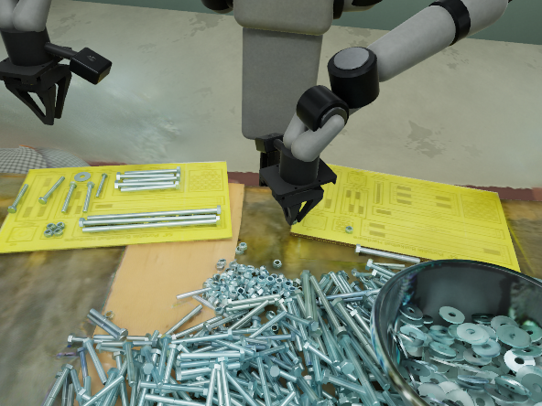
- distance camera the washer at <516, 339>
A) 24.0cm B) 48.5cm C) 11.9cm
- B)
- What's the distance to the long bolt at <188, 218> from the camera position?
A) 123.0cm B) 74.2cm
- B)
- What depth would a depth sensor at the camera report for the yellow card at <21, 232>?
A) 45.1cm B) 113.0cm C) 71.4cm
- C)
